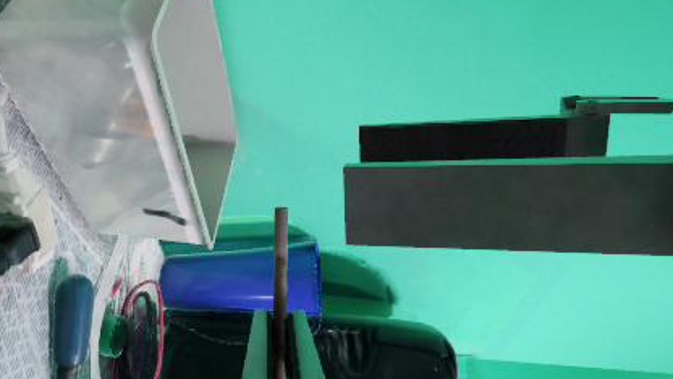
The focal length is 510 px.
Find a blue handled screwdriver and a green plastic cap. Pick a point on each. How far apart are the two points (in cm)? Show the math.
Blue handled screwdriver: at (81, 305), depth ≈ 30.5 cm
Green plastic cap: at (115, 345), depth ≈ 39.1 cm
Gap across the image ≈ 4.9 cm
Depth gap = 39.1 − 30.5 = 8.6 cm
Distance = √(gap across the image² + depth gap²) = √(4.9² + 8.6²) = 9.9 cm
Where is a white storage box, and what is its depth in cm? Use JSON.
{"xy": [151, 167], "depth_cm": 28.8}
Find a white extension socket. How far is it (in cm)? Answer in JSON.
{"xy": [31, 203], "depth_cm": 25.4}
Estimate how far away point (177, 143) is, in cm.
26.9
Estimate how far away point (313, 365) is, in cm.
15.6
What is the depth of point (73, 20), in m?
0.237
